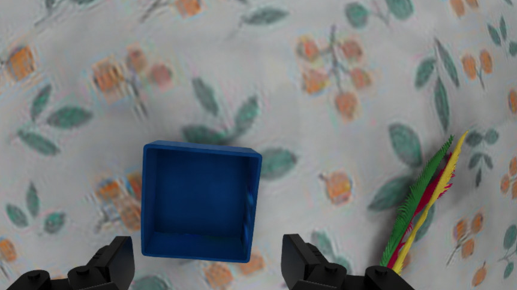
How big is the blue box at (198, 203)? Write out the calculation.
Real size ≈ 6.4 cm
Opposite edges: (194, 259), (203, 143)
Size in pixels = √((203 − 194)² + (259 − 143)²) = 116 px
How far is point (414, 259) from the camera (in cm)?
23.8
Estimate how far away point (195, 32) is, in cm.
19.3
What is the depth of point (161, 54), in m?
0.195
